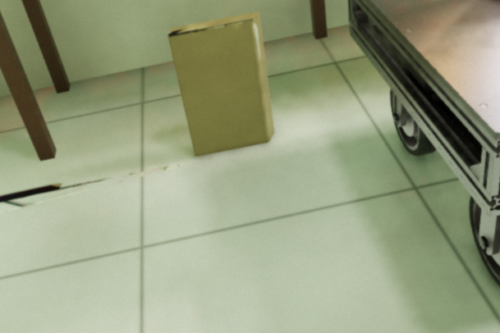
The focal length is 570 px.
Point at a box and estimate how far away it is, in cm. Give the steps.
Pixel: (213, 101)
Endpoints: (180, 93), (267, 75)
Span in pixels = sqrt((267 - 180)**2 + (93 - 75)**2) = 89 px
True span ~ 21.4 cm
Depth = focal length * true span / span in pixels = 570 * 21.4 / 89 = 137.1 cm
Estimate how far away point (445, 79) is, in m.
0.805
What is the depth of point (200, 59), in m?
1.294
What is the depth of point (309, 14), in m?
1.902
